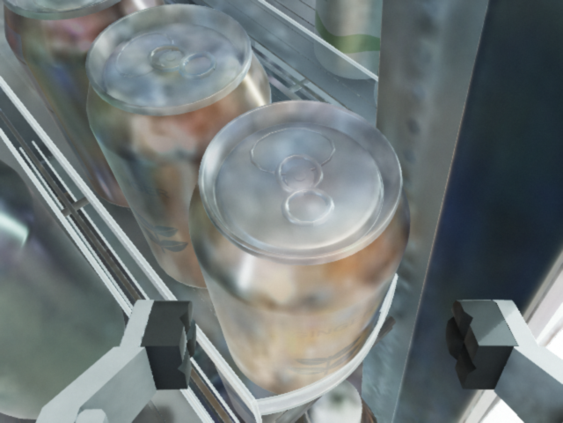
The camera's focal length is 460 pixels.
For this image, determine the depth of pixel (306, 173). Give it in centimetres. around 12.6 cm
How far is pixel (150, 18) from where the picture was taken? Give it in centimetres. around 16.7 cm
How far off is pixel (296, 307) from whoever took this picture? Give it in centimetres. around 11.8 cm
Is the orange can @ (317, 283) nearer than 5 cm to the camera or not? no
Using depth, how far is the orange can @ (317, 283) from pixel (150, 18)? Give it in centimetres. around 11.6 cm
Need depth of pixel (236, 69) from the camera. Give it in centimetres. around 15.3 cm
